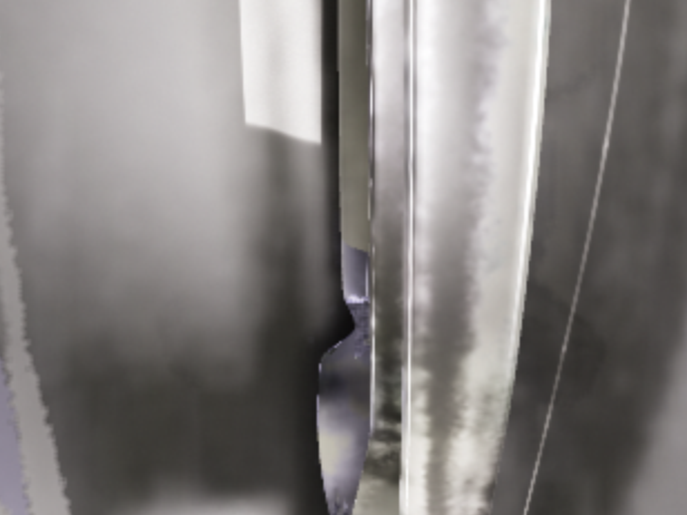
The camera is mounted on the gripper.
Query: Check which of the surface at <74, 507> and the silver knife at <480, 52> is farther from the camera.
a: the silver knife at <480, 52> b: the surface at <74, 507>
Result: b
Query: Report the depth value at the surface at <362, 65>.
a: 39mm b: 92mm c: 60mm
Result: b
Query: What's the z-distance of the surface at <59, 101> from the camera?
a: 84mm b: 169mm
Result: a
Query: how far away is the surface at <257, 175> from the camera in this shot
a: 106mm b: 50mm
Result: a
Query: Distance of the surface at <177, 150> from the lens?
a: 157mm b: 99mm c: 63mm d: 247mm
Result: b
Query: What distance separates the surface at <101, 150> from the silver knife at <480, 52>?
a: 176mm b: 34mm c: 102mm d: 59mm
Result: d
Query: Distance from the surface at <177, 150> to the surface at <74, 507>?
a: 39mm b: 55mm c: 78mm
Result: b
